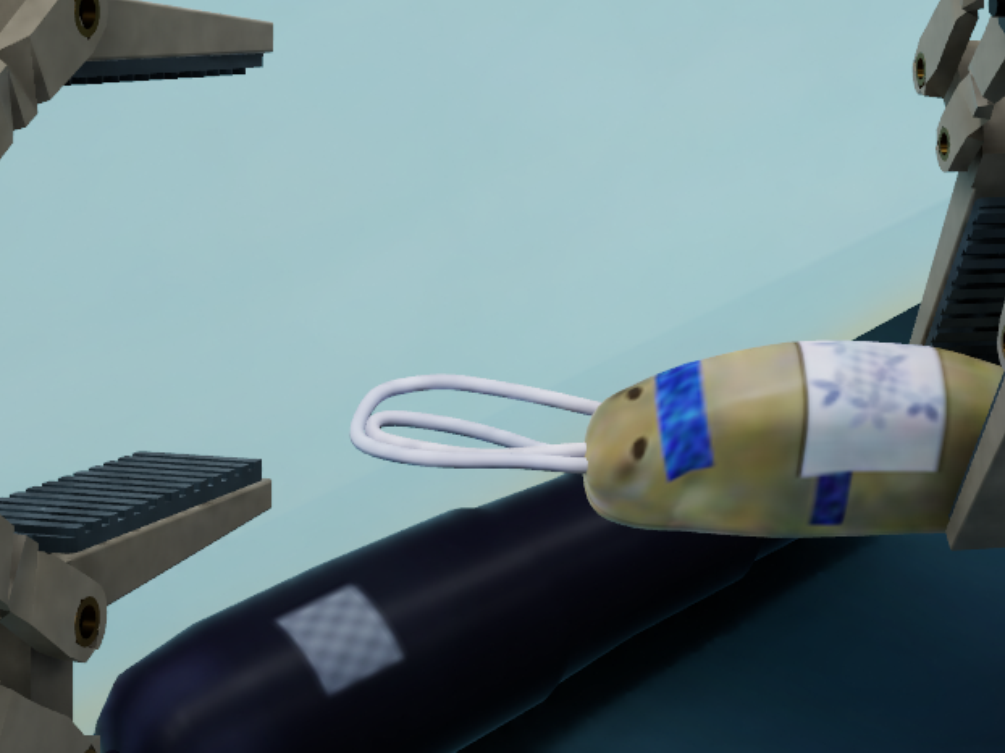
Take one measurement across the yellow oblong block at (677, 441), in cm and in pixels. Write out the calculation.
True span ≈ 3.0 cm
Edges: (677, 367), (677, 529)
Span in the image = 529 − 367 = 162 px
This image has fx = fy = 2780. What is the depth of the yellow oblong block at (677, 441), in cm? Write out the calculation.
Depth = focal length × true span / span in the image = 2780 × 3.0 / 162 = 51.5 cm
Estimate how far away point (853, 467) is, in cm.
49.6
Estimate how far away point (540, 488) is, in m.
0.60
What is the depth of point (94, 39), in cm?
32.6
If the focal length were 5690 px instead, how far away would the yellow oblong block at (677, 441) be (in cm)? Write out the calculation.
Depth = focal length × true span / span in the image = 5690 × 3.0 / 162 = 105.4 cm
